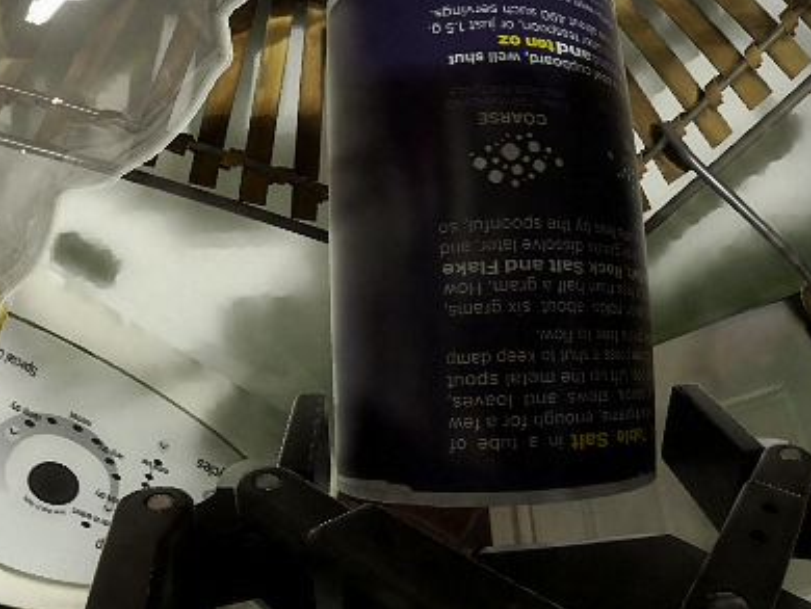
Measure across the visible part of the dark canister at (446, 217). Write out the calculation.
Physical size ~ 7.6 cm
Opposite edges: (328, 221), (642, 211)
Apparent size = sqrt((642 - 328)**2 + (221 - 211)**2) = 314 px
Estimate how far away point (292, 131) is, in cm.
28.1
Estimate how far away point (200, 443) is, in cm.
43.2
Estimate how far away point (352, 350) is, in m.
0.155
